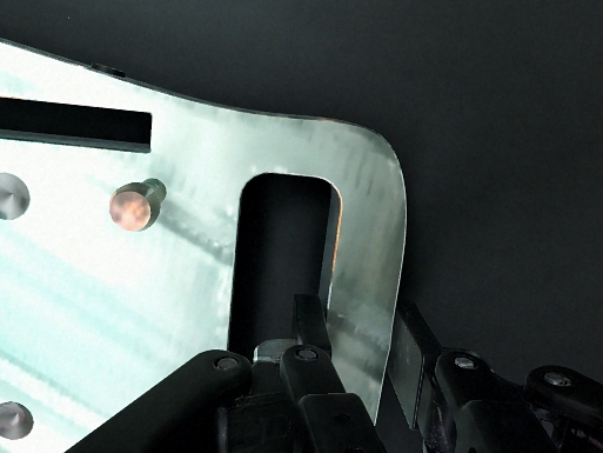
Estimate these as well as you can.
From the camera's point of view, is the spot at (109,128) or the spot at (526,348) farther away? -> spot at (526,348)
Is the spot at (73,339) or the spot at (521,392) the nearer one? -> spot at (521,392)
Does the camera see the spot at (104,326) at a greater distance than the spot at (517,111)? -> No.
